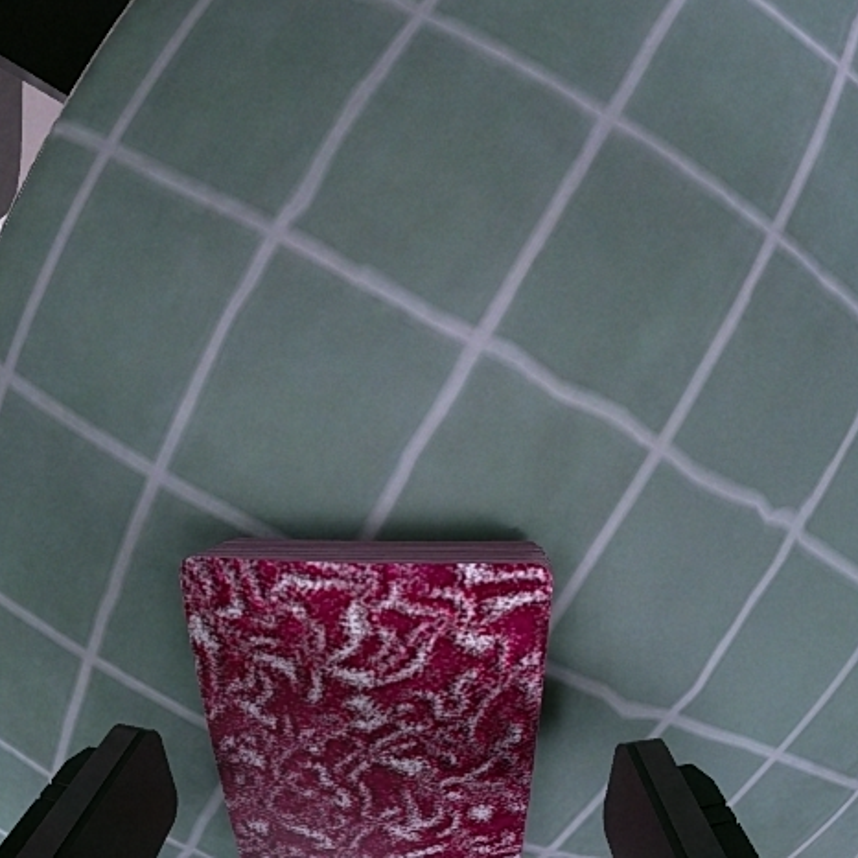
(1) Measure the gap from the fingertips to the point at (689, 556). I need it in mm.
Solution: Roughly 69 millimetres
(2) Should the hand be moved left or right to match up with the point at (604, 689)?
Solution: Right
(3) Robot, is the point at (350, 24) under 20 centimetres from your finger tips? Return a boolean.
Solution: True
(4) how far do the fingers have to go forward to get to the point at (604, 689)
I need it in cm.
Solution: Roughly 2.1 centimetres
